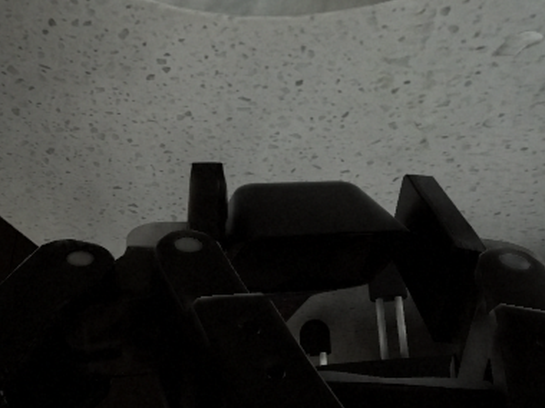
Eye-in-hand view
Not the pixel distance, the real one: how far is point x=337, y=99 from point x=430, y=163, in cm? 6.2 cm.
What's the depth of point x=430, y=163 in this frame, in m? 0.306 m.
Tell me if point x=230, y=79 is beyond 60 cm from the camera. No.
